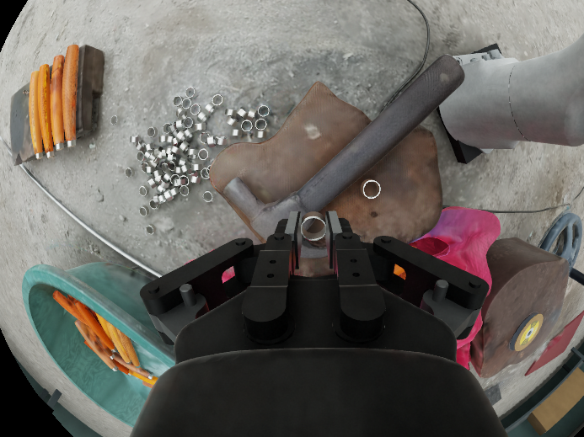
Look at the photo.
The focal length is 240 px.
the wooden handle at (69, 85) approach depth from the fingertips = 11.6 centimetres.
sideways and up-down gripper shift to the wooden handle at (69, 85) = Left 39.6 centimetres, up 17.3 centimetres.
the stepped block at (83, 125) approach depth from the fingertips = 14.2 centimetres.
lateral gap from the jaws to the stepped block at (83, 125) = Left 38.5 centimetres.
